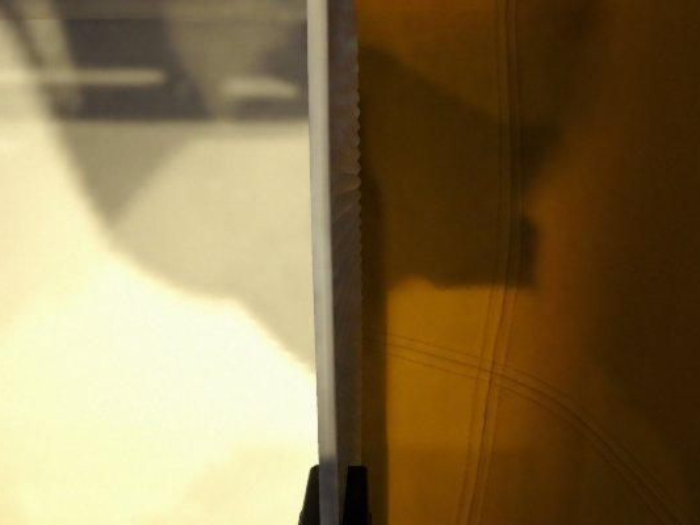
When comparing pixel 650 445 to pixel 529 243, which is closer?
pixel 650 445

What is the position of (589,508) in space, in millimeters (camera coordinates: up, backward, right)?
(-105, -228, 102)

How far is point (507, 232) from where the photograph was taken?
27.1 centimetres

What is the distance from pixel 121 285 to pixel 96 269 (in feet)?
0.049

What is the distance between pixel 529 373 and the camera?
0.271 metres

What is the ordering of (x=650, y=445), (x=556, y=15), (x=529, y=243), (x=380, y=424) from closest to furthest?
(x=650, y=445), (x=556, y=15), (x=529, y=243), (x=380, y=424)

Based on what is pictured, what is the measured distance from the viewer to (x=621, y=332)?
0.205m

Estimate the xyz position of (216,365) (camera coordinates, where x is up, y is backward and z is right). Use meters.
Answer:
(-0.054, -0.285, -0.070)

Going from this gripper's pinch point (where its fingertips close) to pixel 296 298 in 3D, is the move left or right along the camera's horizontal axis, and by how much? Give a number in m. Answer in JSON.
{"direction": "left", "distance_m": 0.024}

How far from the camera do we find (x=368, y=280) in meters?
0.318

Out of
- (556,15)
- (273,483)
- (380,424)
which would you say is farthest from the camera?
(380,424)

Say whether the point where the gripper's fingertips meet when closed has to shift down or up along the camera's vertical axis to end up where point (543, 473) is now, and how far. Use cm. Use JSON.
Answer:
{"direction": "down", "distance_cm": 3.6}

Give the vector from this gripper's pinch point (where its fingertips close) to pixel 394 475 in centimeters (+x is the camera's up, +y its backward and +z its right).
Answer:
(-6.0, -16.5, 3.0)

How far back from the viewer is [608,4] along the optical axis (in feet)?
0.613

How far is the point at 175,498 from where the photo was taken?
30.0cm

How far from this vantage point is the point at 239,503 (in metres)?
0.297

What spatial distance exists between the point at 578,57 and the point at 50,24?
0.241 metres

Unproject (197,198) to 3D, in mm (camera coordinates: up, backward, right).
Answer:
(32, -272, -75)

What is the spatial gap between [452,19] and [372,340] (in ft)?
0.591

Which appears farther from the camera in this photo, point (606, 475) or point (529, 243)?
point (529, 243)

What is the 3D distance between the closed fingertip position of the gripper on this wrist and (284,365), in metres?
0.123

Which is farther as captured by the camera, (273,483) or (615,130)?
(273,483)

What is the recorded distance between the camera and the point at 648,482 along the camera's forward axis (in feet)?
0.620

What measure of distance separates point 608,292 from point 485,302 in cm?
8.0

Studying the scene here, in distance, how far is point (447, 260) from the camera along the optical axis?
0.294m

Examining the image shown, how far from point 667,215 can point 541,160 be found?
0.256ft

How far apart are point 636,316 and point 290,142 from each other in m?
0.168
